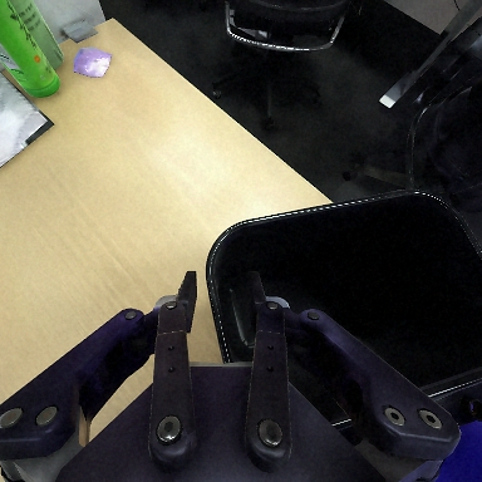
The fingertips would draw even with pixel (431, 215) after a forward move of 34 millimeters.
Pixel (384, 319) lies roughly 201 millimeters from the fingertips.
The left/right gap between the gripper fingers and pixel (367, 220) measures 133 millimeters to the right.
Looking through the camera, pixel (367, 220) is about 207 millimeters away.
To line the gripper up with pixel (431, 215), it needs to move 164 millimeters to the right.
